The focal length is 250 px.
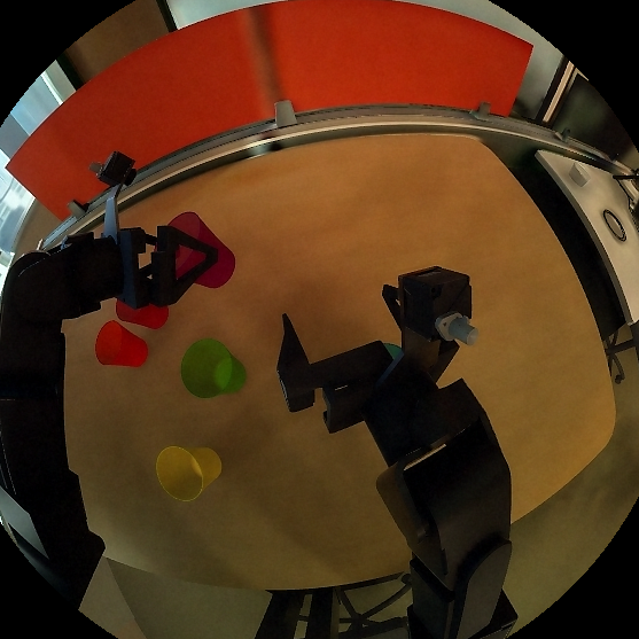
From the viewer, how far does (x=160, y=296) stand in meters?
0.177

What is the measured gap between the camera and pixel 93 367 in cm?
39.2

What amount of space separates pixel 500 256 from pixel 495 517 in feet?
1.553

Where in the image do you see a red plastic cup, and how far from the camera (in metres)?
[109, 339], 0.347 metres

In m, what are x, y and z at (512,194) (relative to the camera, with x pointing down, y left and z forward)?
(-0.321, -0.494, 0.465)

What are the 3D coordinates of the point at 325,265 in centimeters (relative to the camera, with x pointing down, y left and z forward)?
(-9.1, -1.0, 42.1)

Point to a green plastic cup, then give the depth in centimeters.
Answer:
[207,366], 35.0 centimeters

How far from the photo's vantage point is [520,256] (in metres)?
0.407

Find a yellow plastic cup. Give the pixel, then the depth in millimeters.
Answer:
(204, 466), 266 millimeters

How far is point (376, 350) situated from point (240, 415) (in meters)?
0.277

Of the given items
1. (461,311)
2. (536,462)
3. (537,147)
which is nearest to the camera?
(461,311)

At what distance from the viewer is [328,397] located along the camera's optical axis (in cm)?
14.2

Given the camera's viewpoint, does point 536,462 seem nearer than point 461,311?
No

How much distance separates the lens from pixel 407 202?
459 millimetres

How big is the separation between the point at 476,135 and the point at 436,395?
2.959 ft

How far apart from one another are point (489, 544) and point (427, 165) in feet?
2.201

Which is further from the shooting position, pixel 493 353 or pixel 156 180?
pixel 156 180

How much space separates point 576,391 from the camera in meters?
0.307

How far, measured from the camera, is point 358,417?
17.8cm

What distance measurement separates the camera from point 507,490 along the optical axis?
99mm
